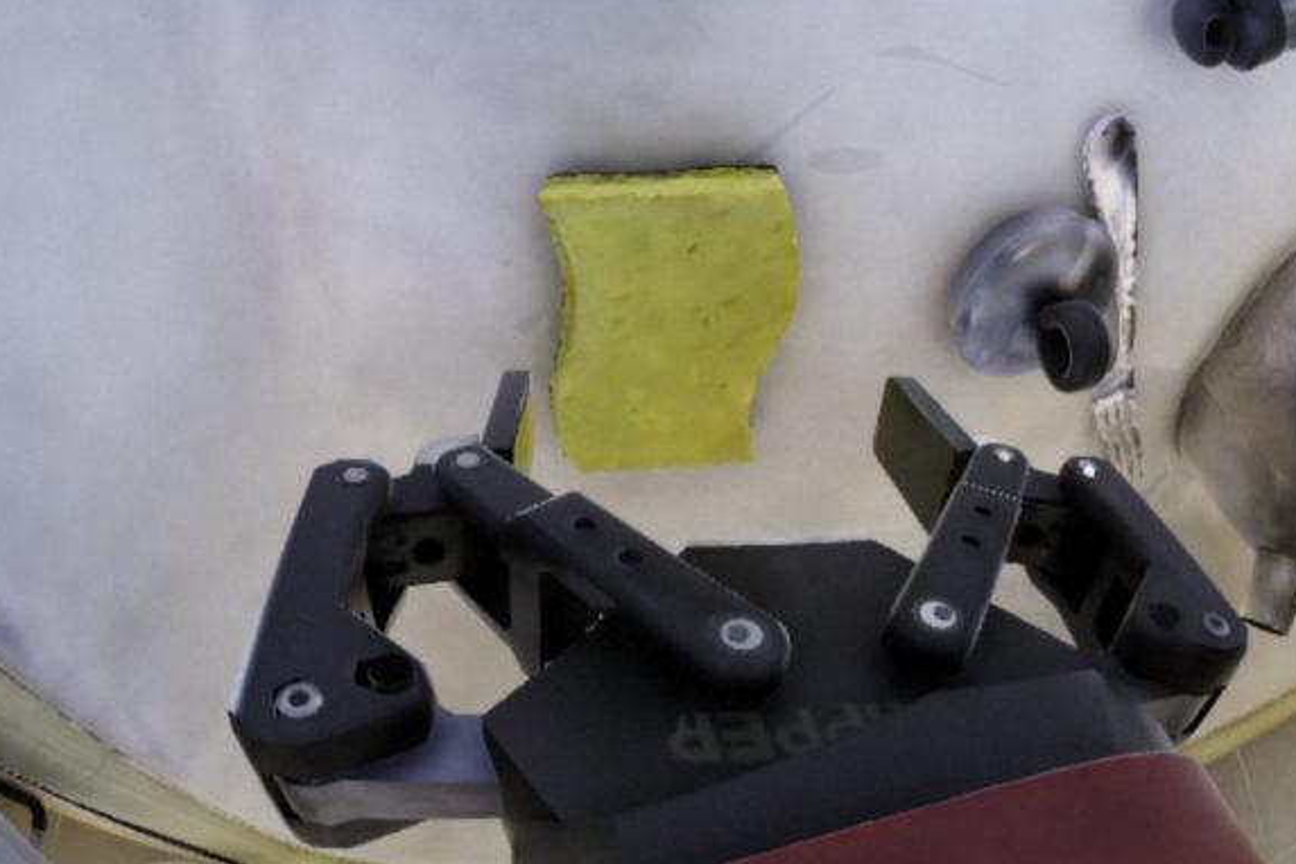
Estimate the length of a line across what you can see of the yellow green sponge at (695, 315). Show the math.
Real size ≈ 7.2 cm
Edges: (561, 324), (793, 309)
Size in pixels = √((793 - 561)² + (324 - 309)²) = 232 px
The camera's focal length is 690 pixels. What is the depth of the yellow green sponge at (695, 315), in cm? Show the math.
Distance from the camera = focal length × real size / size in pixels = 690 × 7.2 / 232 = 21.4 cm
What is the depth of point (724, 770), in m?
0.061
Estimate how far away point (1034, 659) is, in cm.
7.2
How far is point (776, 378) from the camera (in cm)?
25.8
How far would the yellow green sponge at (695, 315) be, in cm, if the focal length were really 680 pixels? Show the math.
Distance from the camera = focal length × real size / size in pixels = 680 × 7.2 / 232 = 21.1 cm
